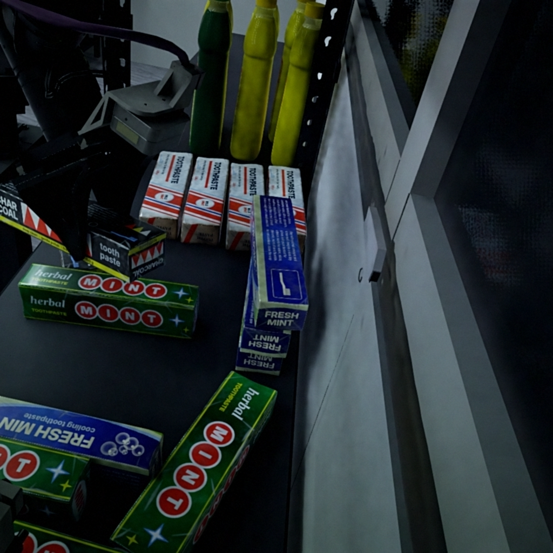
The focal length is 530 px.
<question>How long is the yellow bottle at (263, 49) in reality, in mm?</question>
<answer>249 millimeters</answer>
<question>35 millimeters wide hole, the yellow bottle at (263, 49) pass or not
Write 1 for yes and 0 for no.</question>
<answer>0</answer>
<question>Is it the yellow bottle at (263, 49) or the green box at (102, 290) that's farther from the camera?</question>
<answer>The yellow bottle</answer>
